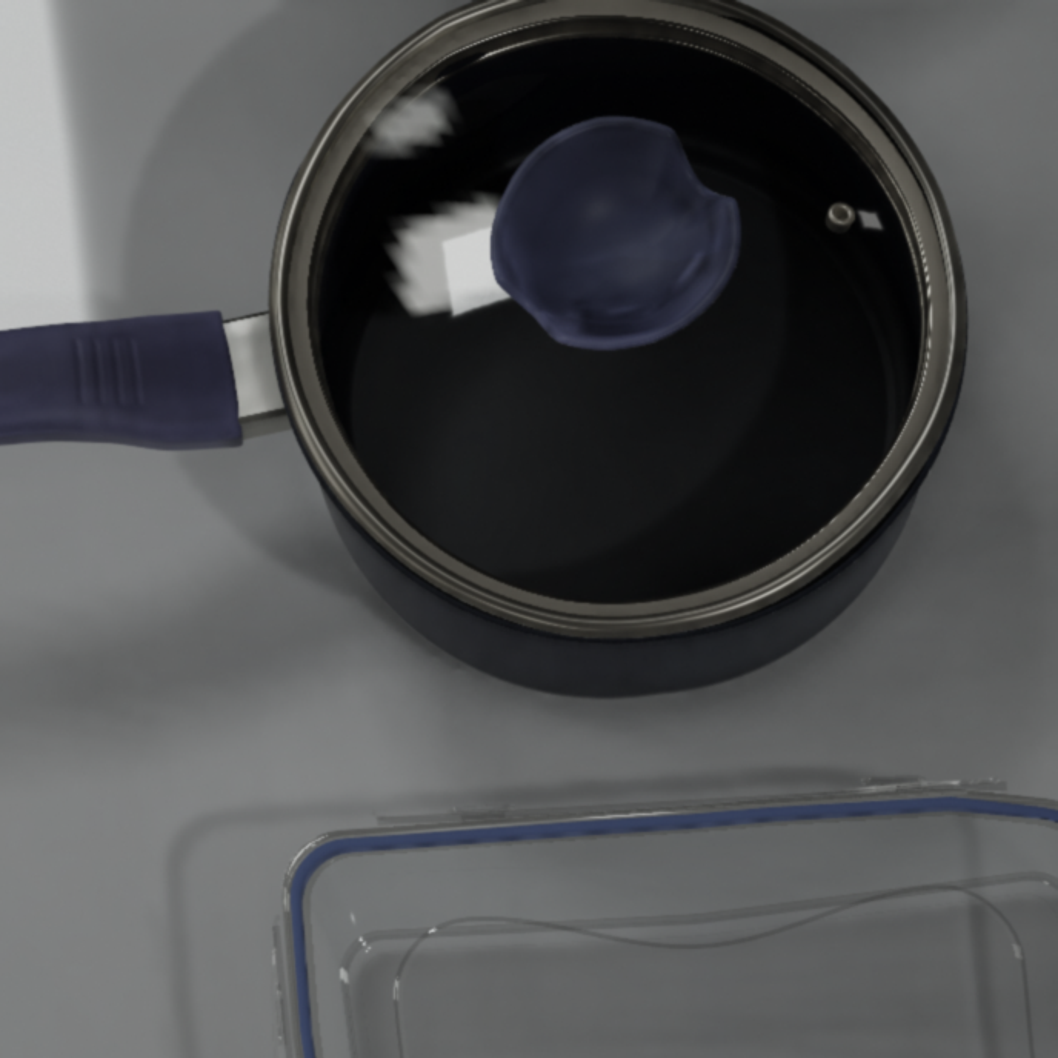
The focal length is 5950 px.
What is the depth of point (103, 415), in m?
1.436
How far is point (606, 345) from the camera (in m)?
1.382
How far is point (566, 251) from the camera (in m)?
1.404
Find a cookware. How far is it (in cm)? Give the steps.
Location: (448, 211)
Edges: (269, 319), (965, 319)
Span in the image = 965 - 269 = 696 px
True span ≈ 16.7 cm
Distance from the camera = focal length * true span / span in the image = 5950 * 16.7 / 696 = 142.8 cm
